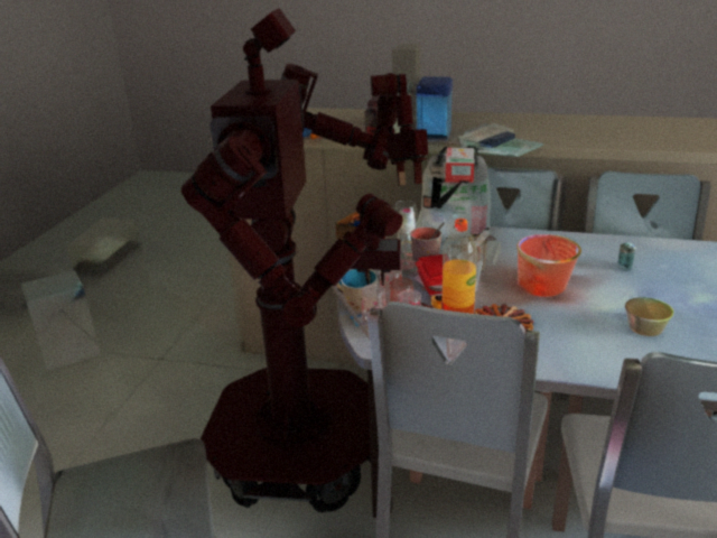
[INFO] far object the blue bin located at <433, 89> vs the chair located at <492, 415>: the blue bin
[INFO] point <419, 119> observed depth: 2.38 m
[INFO] the orange juice bottle located at <464, 278> camera range: 1.71 m
[INFO] depth to point <705, 379>: 1.29 m
[INFO] true distance the blue bin located at <433, 89> to the chair located at <492, 415>: 1.20 m
[INFO] spatial distance the orange juice bottle located at <464, 278> to point <222, 408>: 1.07 m
